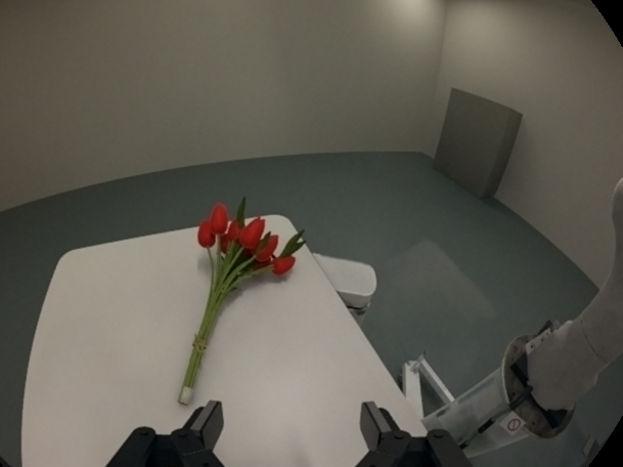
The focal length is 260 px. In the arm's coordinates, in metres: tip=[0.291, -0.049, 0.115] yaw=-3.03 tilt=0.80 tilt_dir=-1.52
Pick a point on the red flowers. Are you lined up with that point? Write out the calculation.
Red flowers: at (240, 240)
Spot straight below the gripper: (284, 442)
Offset right in the picture: about -0.078 m
Offset up in the picture: about 0.271 m
Picture right, in the arm's axes = (cos(yaw), sin(yaw)) = (cos(-3.03), sin(-3.03)) = (-0.994, -0.111)
Picture up, in the arm's axes = (-sin(yaw), cos(yaw)) = (0.111, -0.994)
Move = offset right * picture right + offset up * picture up = -0.078 * (-0.994, -0.111) + 0.271 * (0.111, -0.994) = (0.108, -0.261) m
Target = tip + move = (0.291, -0.049) + (0.108, -0.261) = (0.399, -0.310) m
Length of the move = sqrt(0.108^2 + (-0.261)^2) = 0.282 m
Lined up (within 0.02 m)? 0.282 >= 0.02, so no
